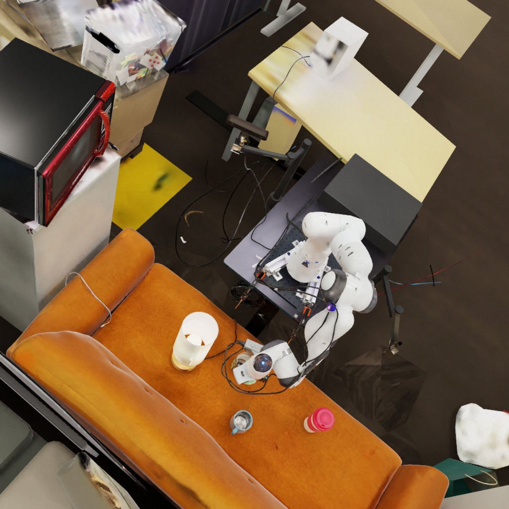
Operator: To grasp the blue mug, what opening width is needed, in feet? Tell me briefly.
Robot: The blue mug is roughly 0.3 ft across.
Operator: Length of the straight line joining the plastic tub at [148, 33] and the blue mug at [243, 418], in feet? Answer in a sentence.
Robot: The estimated distance from the blue mug at [243, 418] to the plastic tub at [148, 33] is 5.8 ft.
